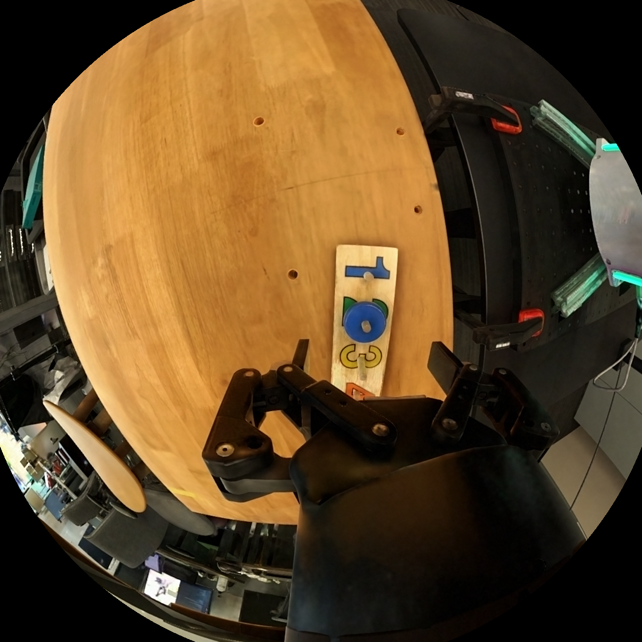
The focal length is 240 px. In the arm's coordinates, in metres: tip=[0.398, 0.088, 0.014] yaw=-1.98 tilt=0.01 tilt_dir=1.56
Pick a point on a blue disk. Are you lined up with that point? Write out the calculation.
Blue disk: at (354, 332)
Going straight down, the gripper lands at: (362, 323)
Error right in the image ≈ -0.008 m
Error up in the image ≈ -0.004 m
Image right, in the arm's axes = (cos(yaw), sin(yaw)) = (cos(-1.98), sin(-1.98)) = (-0.398, -0.917)
Image up, in the arm's axes = (-sin(yaw), cos(yaw)) = (0.917, -0.398)
Move = error right × image right + error up × image up = -0.008 × (-0.398, -0.917) + (-0.004) × (0.917, -0.398) = (0.000, 0.009) m
Goal = tip + move = (0.398, 0.088) + (0.000, 0.009) = (0.398, 0.097) m
Distance to move = √(0.000² + 0.009²) = 0.009 m
Lined up (within 0.02 m)? 0.009 < 0.02, so yes
